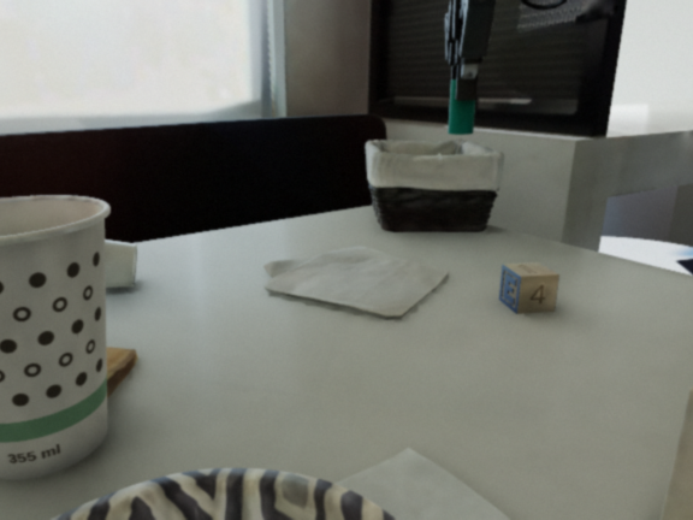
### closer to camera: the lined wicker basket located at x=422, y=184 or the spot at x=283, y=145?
The lined wicker basket located at x=422, y=184

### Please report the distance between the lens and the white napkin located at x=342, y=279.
Around 18.5 inches

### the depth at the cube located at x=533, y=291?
Around 16.3 inches

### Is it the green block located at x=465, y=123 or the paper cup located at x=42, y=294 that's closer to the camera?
The paper cup

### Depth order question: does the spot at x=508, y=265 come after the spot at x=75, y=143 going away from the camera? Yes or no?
No

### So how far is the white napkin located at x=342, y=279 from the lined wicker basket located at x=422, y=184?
Around 7.6 inches

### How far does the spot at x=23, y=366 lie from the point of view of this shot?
Around 8.4 inches

